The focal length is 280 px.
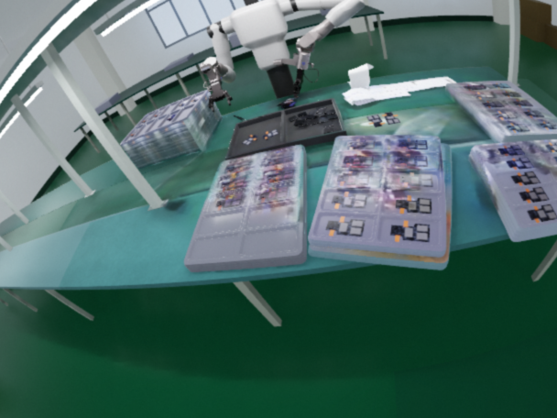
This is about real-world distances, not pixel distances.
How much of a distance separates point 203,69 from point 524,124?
1290 millimetres

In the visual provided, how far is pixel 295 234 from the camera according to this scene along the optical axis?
2.358 ft

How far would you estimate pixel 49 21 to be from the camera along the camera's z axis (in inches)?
13.32

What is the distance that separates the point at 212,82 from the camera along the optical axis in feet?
3.824

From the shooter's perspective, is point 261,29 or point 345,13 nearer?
point 345,13

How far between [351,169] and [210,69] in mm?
770

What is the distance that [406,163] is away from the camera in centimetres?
74.8

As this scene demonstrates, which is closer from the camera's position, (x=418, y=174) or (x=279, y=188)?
(x=418, y=174)

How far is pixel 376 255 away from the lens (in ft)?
1.974

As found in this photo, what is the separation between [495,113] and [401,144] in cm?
45.9

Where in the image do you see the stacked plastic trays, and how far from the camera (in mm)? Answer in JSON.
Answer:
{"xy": [507, 213], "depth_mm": 534}

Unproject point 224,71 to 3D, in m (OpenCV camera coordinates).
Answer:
(-0.277, -0.729, 1.314)

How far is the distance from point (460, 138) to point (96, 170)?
2258 mm

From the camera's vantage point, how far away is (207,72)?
109.8cm

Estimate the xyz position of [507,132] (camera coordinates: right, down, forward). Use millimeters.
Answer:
(784, -273, 698)

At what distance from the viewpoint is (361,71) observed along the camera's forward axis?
115.4 centimetres

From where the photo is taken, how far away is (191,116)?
3.960 ft

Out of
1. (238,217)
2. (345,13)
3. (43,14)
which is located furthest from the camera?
(345,13)

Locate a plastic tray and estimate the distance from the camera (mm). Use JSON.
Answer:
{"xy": [254, 228], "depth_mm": 772}
